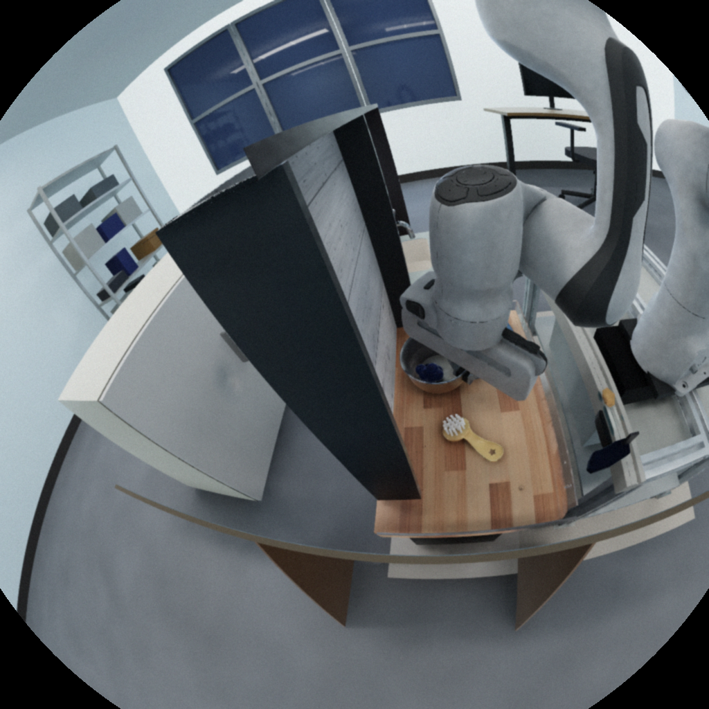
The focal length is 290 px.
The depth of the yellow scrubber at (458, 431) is 0.380 m.
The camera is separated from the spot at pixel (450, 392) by 0.445 m.
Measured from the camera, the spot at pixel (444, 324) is 0.299 m away.
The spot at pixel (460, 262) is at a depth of 0.222 m.
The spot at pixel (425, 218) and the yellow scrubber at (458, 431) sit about 1.997 m from each other.
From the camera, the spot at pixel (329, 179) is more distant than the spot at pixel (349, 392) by 0.099 m.
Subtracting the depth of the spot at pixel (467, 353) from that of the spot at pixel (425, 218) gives 1.641 m.
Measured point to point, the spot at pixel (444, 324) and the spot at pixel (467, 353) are 0.071 m apart.
